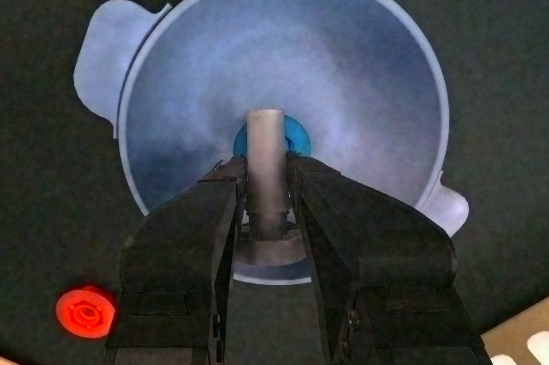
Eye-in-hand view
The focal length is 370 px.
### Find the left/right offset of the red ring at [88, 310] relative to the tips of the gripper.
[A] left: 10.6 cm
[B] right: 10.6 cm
A

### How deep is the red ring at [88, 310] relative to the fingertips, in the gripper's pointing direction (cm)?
0.7 cm.

